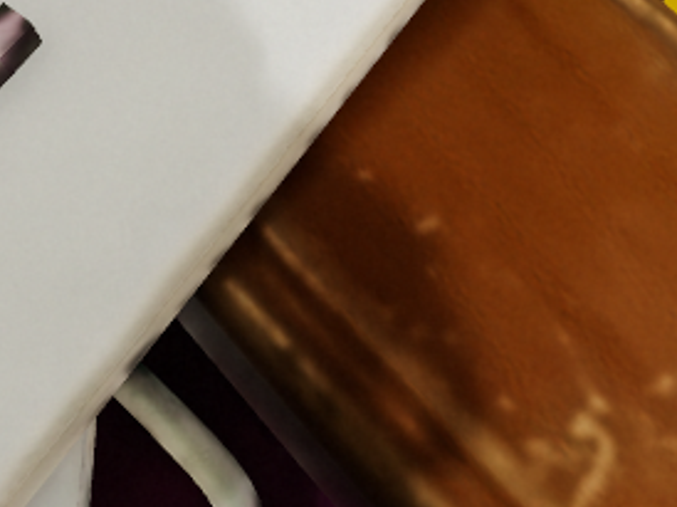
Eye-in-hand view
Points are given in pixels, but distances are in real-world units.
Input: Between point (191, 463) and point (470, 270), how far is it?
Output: 3.3 in.
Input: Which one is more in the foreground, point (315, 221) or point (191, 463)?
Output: Point (315, 221).
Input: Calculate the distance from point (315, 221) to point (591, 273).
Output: 1.9 in.
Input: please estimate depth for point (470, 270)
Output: 4.6 in.
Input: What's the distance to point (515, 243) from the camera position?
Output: 4.7 in.
